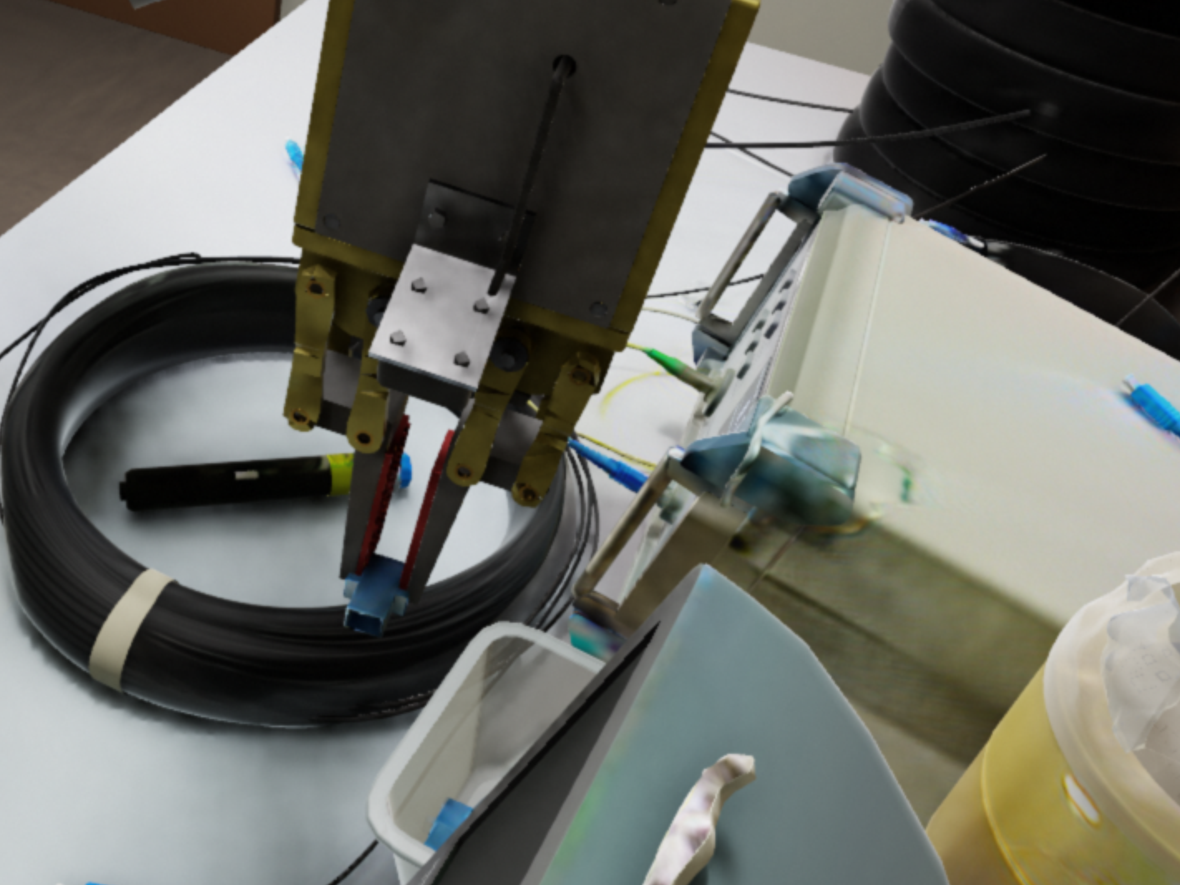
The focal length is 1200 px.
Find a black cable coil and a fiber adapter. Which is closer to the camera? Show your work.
Black cable coil: at (233, 306), depth ≈ 72.1 cm
Fiber adapter: at (382, 575), depth ≈ 39.0 cm
Compare the depths: 39.0 < 72.1
Closer to the camera: fiber adapter
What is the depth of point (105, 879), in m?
0.47
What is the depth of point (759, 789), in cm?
24.4
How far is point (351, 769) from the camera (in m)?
0.53
